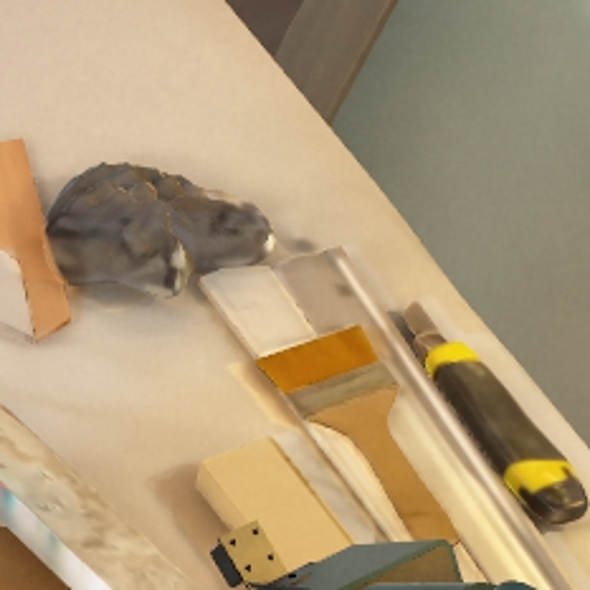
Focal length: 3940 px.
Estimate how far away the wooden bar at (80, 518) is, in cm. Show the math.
Actual span ≈ 5.0 cm
Opposite edges: (42, 559), (102, 496)
Apparent span = √((102 − 42)² + (559 − 496)²) = 87 px
Depth = focal length × actual span / apparent span = 3940 × 5.0 / 87 = 226.4 cm
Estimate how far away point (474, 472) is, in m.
2.335
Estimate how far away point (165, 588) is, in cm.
216.5
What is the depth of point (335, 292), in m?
2.420
